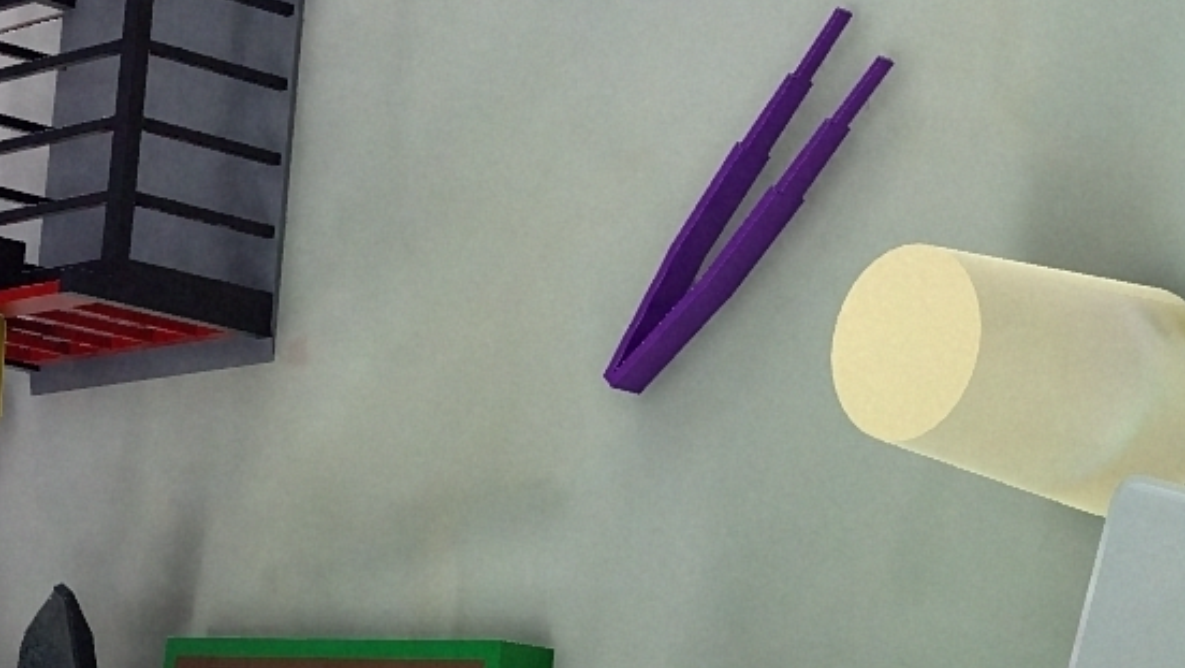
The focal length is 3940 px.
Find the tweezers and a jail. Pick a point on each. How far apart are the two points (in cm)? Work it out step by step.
Tweezers: pixel (657, 314), depth ≈ 116.7 cm
Jail: pixel (207, 205), depth ≈ 134.5 cm
Difference across the image ≈ 15.8 cm
Depth difference = 134.5 − 116.7 = 17.8 cm
Straight-line distance = √(difference across the image² + depth difference²) = √(15.8² + 17.8²) = 23.8 cm
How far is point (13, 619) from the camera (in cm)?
138.6
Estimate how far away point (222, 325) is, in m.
1.293
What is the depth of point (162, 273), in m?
1.278
